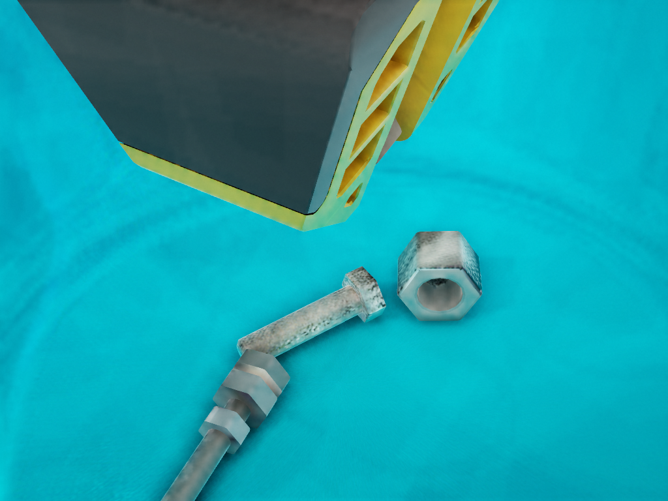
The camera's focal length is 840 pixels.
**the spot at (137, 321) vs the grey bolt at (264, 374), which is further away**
spot at (137, 321)

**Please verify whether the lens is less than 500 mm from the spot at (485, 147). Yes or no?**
Yes

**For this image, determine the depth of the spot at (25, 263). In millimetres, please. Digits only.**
248

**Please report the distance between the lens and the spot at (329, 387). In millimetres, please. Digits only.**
213

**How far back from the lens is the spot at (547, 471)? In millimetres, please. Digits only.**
187

